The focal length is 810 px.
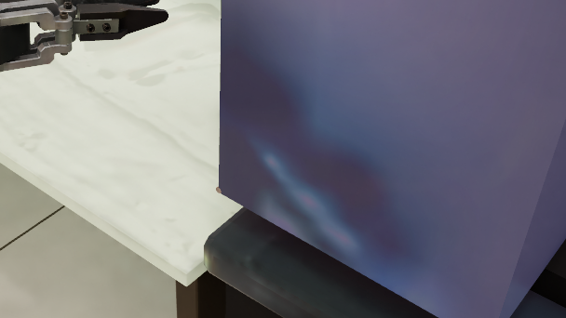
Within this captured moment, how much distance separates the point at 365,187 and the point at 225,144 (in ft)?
0.380

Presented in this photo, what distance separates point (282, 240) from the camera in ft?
1.984

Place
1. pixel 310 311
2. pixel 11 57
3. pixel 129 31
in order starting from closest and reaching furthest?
1. pixel 11 57
2. pixel 129 31
3. pixel 310 311

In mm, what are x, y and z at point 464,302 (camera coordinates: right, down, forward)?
(111, 88, 501)

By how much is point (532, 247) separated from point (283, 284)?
17.6cm

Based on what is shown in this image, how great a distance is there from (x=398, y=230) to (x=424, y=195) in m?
0.037

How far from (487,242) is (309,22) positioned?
162 mm

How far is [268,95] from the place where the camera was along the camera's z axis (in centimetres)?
51.9

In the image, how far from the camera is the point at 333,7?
17.78 inches

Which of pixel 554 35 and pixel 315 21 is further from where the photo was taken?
pixel 315 21

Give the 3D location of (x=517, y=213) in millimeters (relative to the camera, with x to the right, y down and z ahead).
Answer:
(127, 29, 443)

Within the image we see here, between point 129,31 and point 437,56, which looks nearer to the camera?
point 437,56

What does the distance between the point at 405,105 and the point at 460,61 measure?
0.155ft

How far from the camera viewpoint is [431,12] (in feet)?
1.359

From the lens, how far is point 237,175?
580mm

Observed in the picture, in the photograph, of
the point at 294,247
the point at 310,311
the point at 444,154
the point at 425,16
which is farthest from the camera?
the point at 294,247

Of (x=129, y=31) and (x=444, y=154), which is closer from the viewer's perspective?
(x=444, y=154)

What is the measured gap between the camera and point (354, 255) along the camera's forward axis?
1.783 ft

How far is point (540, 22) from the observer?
1.248ft

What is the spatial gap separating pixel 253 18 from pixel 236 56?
0.114ft

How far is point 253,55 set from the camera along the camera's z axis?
510 mm

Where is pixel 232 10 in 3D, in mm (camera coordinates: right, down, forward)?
(-32, -92, 502)

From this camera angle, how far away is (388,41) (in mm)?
440
